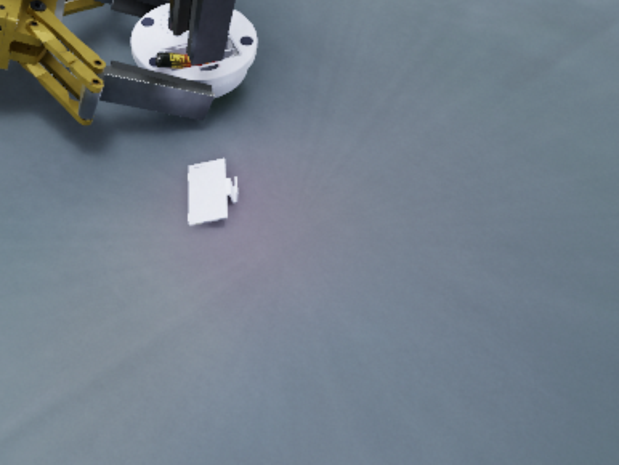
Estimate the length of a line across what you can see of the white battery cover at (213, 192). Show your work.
True size ≈ 2.9 cm
Endpoints: (189, 192), (236, 192)
Size in pixels = 236 - 189 = 47 px
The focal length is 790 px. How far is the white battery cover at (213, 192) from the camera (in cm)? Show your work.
Depth = focal length · true size / size in pixels = 790 · 2.9 / 47 = 48.7 cm
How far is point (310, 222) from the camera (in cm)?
46.8
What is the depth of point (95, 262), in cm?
44.9
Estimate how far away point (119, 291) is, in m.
0.43
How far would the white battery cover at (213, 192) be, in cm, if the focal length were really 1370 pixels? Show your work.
Depth = focal length · true size / size in pixels = 1370 · 2.9 / 47 = 84.5 cm
